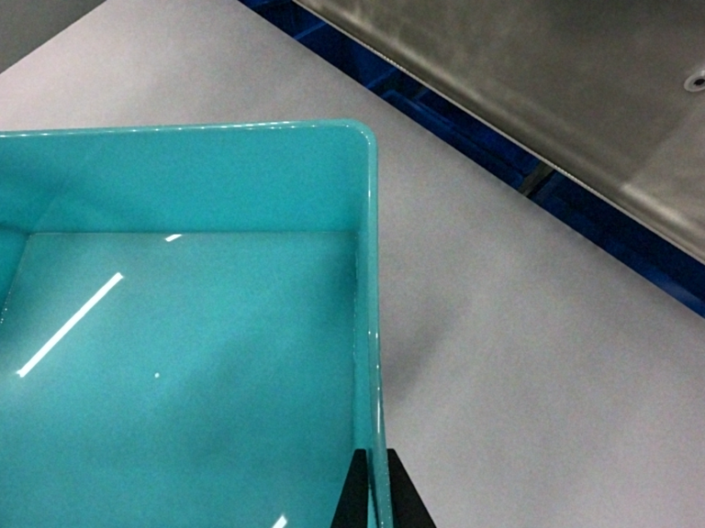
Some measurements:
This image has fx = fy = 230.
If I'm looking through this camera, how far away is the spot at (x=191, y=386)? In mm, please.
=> 159
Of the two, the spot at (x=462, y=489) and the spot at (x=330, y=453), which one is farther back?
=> spot at (x=462, y=489)
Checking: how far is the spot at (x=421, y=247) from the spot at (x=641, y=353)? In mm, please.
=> 216
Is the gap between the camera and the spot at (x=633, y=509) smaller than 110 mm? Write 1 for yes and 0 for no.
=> 0
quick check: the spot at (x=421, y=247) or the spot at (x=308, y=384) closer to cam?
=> spot at (x=308, y=384)
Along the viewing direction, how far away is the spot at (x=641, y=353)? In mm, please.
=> 210
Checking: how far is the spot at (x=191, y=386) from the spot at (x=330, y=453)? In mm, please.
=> 104
